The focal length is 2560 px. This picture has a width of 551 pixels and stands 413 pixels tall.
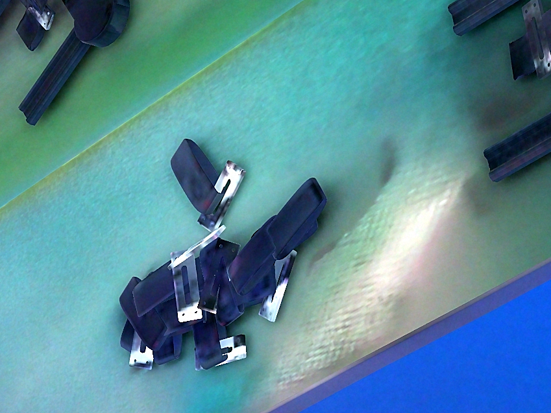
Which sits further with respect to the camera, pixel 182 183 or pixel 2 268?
pixel 2 268

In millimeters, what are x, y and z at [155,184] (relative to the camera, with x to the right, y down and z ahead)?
(-99, -18, 2106)

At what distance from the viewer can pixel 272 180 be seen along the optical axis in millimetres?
2006

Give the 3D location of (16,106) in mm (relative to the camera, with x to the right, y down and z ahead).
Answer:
(-228, -88, 2257)

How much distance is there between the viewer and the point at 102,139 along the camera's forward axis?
216.4 cm

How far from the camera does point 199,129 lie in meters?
2.078

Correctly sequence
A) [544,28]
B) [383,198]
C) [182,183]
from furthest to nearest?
[182,183]
[383,198]
[544,28]

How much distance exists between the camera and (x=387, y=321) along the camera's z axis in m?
1.893

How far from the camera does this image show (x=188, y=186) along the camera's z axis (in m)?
2.051

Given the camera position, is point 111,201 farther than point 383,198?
Yes

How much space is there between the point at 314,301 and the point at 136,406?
0.210 metres

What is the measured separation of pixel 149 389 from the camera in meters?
2.069

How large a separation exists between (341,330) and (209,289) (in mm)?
129

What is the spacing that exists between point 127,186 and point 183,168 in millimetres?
88

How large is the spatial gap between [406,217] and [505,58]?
0.142 metres

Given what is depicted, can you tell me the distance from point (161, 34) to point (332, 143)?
0.237 meters

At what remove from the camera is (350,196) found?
6.370ft

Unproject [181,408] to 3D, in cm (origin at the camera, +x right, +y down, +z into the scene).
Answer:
(-7.5, 16.1, 203.8)

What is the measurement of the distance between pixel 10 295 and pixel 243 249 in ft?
1.022

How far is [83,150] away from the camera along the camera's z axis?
7.153ft

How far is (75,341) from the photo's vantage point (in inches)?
84.47

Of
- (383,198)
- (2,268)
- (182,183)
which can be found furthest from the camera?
(2,268)

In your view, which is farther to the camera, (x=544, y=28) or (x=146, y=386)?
(x=146, y=386)
